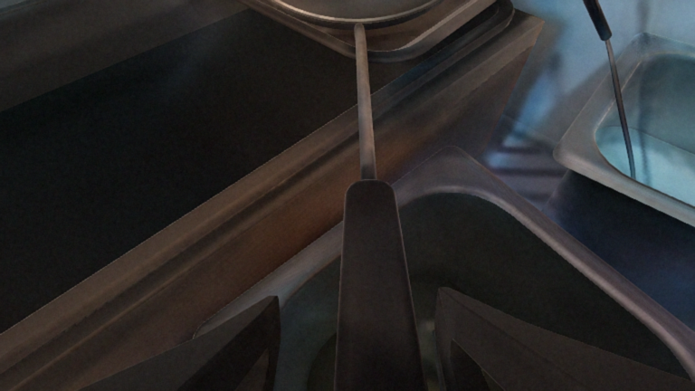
**Find the distance between the black handled ladle at (595, 14) and the camera.**
199 millimeters

**Find the distance between the point at (104, 365) and the camera.**
158 millimeters

**Find the distance between the point at (295, 310) and the camera.**
169 millimeters

**Find the distance between the point at (170, 213) and the camera.**
252 millimeters

**Find the distance between the point at (328, 351) and the camera.**
233 millimeters

**Find the distance between the point at (161, 207) and the camera.**
255 millimeters

**Say which is more distant from the camera: the point at (134, 100) or the point at (139, 265).**
The point at (134, 100)

